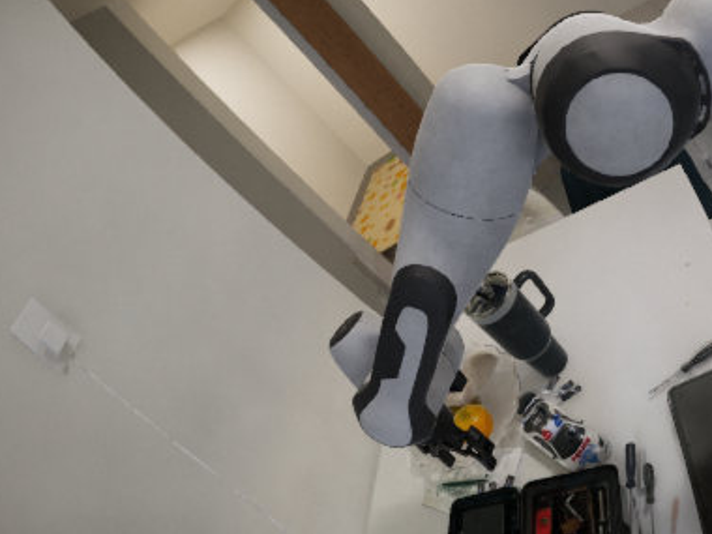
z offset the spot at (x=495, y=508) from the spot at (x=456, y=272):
27.8 centimeters
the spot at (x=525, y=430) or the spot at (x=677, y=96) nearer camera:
The spot at (x=677, y=96)
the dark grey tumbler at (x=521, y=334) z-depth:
73.7 centimeters
